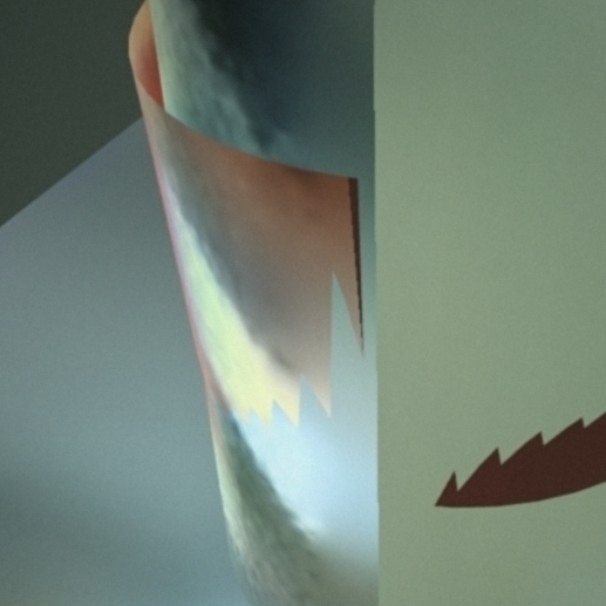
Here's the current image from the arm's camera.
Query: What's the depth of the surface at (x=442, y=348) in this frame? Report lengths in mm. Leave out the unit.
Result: 117
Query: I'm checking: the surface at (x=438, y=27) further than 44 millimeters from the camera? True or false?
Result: True
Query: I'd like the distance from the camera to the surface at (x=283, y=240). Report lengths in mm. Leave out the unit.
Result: 117
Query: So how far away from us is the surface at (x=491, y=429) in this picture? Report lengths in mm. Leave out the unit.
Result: 123
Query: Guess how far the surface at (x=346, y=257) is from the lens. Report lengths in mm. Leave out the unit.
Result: 114
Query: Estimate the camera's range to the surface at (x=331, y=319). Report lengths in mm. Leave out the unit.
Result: 120
